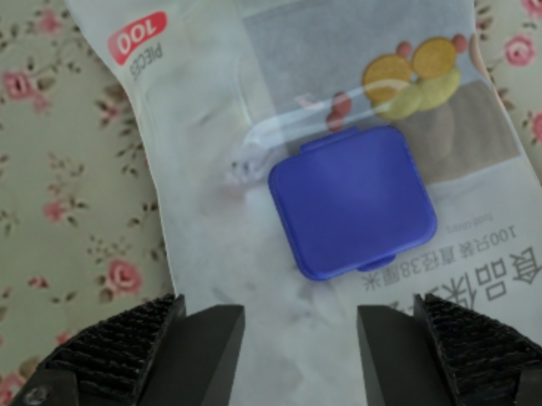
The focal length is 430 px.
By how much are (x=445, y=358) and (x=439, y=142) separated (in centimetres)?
14.5

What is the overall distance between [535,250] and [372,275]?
0.091 m

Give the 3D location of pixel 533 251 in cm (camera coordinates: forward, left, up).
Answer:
(21.7, -13.9, -2.6)

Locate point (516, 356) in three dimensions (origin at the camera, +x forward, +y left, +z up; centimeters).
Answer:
(9.0, -5.5, -3.4)

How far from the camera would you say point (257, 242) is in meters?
0.214

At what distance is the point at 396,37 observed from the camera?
20.1cm

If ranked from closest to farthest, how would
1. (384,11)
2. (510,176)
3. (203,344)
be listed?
1. (203,344)
2. (384,11)
3. (510,176)

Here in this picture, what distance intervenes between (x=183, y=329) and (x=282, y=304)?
97 millimetres

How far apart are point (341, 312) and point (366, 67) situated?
0.383ft

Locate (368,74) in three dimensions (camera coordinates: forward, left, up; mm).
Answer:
(204, -46, 60)

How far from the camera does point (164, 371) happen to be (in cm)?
9.9

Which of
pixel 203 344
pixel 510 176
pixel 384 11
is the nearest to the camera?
pixel 203 344

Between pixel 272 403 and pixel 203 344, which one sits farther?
pixel 272 403

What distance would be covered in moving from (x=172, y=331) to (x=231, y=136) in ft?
0.378

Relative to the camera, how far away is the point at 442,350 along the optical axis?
93 millimetres

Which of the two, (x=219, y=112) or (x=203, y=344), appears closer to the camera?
(x=203, y=344)

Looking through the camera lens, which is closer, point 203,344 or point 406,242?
point 203,344

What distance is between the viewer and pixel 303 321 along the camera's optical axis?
0.688 ft

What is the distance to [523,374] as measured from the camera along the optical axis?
84 mm

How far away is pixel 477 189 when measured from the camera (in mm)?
218

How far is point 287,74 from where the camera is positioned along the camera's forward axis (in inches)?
8.12

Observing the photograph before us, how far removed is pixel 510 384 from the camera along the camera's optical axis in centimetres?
8.2
